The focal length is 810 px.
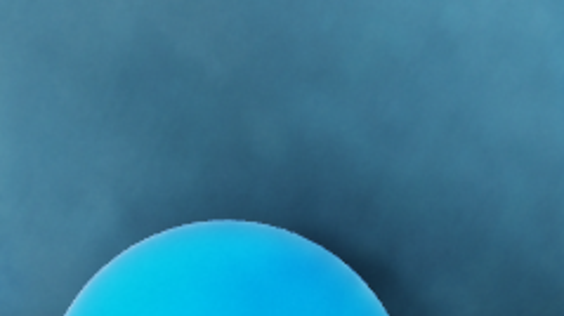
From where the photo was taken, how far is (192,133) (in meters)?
0.165

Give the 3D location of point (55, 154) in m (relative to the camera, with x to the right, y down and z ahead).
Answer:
(-0.047, -0.001, 0.165)

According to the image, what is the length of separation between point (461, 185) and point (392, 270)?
23mm

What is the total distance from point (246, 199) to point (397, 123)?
0.035 meters

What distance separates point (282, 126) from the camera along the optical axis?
0.166 metres

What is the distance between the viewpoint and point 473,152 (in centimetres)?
16.8

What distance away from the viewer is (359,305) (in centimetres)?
12.8

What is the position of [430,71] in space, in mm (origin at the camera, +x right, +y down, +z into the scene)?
(30, -17, 166)

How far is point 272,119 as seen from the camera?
166 millimetres

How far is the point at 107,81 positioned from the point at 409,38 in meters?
0.061

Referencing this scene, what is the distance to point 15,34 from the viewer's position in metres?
0.162

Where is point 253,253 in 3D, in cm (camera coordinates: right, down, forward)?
(-0.4, 1.5, 12.6)

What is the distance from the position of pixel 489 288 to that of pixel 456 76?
4.5 cm

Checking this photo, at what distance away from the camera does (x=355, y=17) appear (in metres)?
0.164

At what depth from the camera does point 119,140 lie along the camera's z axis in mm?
165

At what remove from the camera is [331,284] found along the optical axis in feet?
0.416
